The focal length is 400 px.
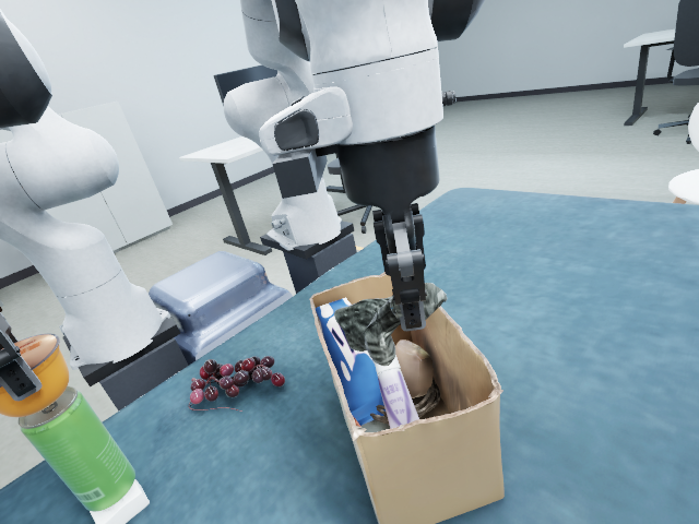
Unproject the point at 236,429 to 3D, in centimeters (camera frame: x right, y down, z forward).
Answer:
(-15.5, 23.0, 54.4)

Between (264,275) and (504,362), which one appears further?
(264,275)

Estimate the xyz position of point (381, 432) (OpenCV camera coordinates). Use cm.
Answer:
(2.5, 13.4, 31.0)

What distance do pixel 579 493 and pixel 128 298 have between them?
73.2 cm

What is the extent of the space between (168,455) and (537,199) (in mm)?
958

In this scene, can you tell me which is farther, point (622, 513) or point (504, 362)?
point (504, 362)

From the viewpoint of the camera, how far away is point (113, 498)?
44.8cm

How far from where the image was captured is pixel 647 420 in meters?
0.438

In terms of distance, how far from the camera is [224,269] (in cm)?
94.1

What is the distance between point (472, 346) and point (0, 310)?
0.461m

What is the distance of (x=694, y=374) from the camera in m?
0.477

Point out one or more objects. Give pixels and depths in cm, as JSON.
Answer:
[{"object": "white capped tube", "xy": [392, 382], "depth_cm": 48.1}, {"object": "green can", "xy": [84, 447], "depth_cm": 41.6}, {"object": "white box", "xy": [127, 508], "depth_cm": 45.3}, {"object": "red grapes", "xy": [263, 373], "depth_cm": 57.7}]

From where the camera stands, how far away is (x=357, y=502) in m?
0.423

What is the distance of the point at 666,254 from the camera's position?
2.281ft

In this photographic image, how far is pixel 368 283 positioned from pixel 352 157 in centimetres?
26.4

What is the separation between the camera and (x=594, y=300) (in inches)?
24.73

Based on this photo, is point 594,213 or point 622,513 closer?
point 622,513

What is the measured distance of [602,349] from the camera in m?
0.538
